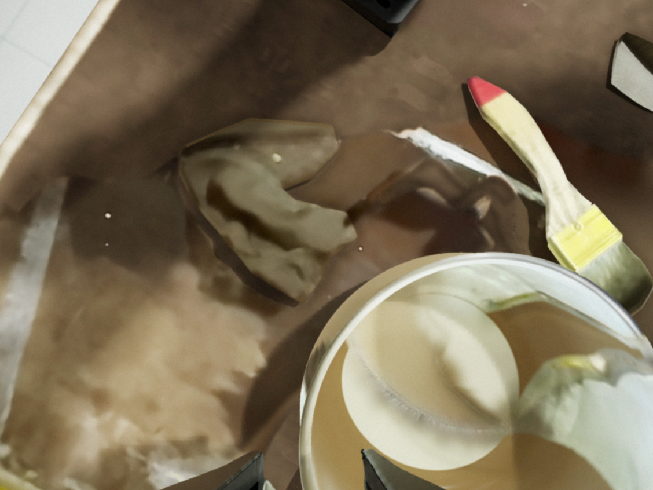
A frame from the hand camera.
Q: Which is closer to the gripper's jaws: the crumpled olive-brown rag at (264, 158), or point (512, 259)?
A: point (512, 259)
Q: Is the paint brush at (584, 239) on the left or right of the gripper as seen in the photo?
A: right
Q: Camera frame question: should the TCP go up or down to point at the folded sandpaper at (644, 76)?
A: up
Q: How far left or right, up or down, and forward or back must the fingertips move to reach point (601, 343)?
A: right 0.160 meters, then up 0.035 meters, then forward 0.053 meters
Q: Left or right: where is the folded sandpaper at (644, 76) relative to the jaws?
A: right
